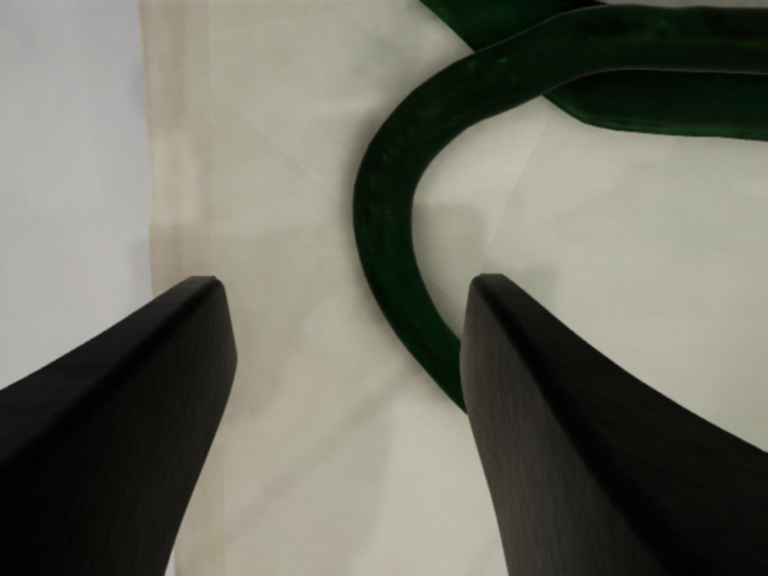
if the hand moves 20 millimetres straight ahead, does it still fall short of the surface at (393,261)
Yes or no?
yes

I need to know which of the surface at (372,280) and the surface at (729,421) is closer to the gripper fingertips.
Nearer: the surface at (372,280)

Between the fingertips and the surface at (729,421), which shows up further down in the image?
In the image, the surface at (729,421) appears further down.

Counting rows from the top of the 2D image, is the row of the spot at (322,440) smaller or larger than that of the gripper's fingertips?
The row number is larger for the spot at (322,440).

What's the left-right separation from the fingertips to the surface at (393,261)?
9 millimetres to the right, more or less.

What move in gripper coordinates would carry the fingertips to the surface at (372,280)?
It's 3 millimetres to the right, 19 millimetres down and 46 millimetres forward in the gripper's frame.

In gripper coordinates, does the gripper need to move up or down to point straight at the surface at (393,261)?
In the tool frame, the vertical direction toward the surface at (393,261) is down.

